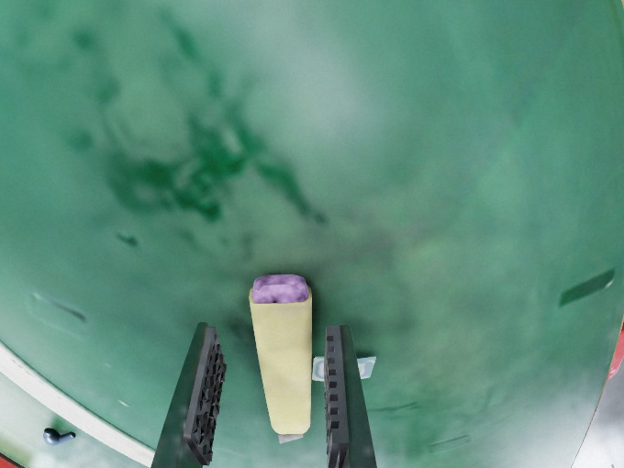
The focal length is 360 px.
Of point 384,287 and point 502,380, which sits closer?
point 384,287

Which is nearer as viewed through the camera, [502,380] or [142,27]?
[142,27]

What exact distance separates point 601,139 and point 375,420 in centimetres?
16.4

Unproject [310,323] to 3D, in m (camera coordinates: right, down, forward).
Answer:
(0.000, 0.029, 0.115)

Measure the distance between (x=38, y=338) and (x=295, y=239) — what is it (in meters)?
0.141

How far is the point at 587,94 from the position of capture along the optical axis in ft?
0.254

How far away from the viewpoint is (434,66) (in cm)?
7.6

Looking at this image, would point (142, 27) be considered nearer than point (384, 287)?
Yes

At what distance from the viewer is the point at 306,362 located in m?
0.126

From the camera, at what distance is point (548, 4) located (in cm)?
6.5

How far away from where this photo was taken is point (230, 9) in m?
0.069

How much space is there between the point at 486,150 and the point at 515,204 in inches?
0.86

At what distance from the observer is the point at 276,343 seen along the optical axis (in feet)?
0.390

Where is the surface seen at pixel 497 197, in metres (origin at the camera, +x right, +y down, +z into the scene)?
(0.055, -0.010, 0.097)

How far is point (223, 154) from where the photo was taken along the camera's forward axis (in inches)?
3.50

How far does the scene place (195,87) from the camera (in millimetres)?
79

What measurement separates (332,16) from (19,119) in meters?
0.092

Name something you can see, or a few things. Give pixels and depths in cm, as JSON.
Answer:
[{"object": "yellow utility knife", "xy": [284, 323], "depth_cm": 11.3}, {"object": "blue grey earbud", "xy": [50, 436], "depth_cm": 21.5}]
